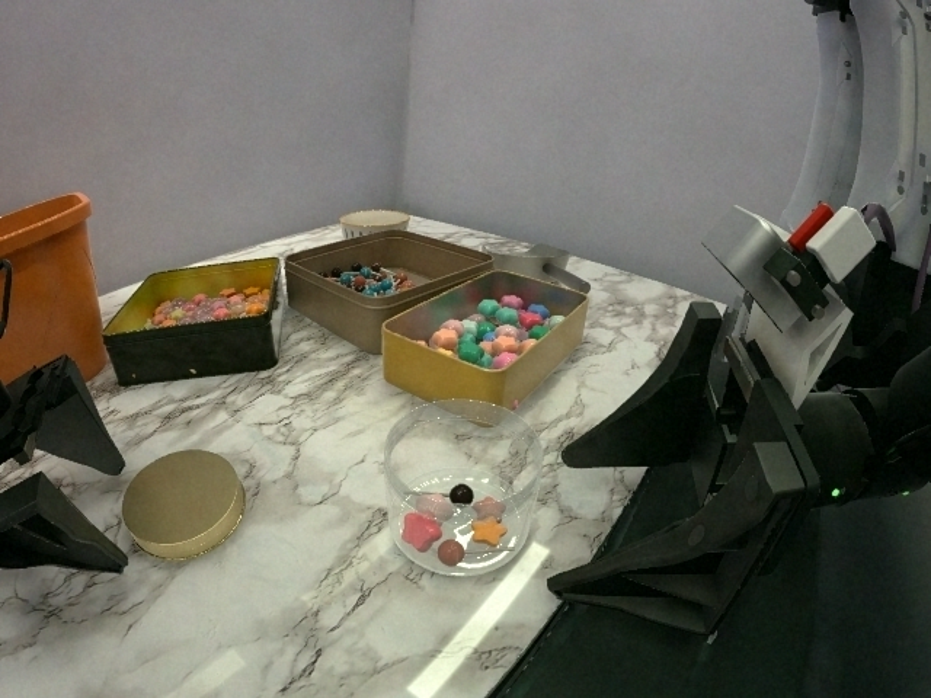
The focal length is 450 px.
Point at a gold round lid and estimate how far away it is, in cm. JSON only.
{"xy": [169, 499], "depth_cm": 21.8}
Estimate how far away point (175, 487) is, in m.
0.227
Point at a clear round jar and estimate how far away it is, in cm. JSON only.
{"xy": [479, 454], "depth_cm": 27.4}
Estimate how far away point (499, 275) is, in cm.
48.8
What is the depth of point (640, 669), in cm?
16.2
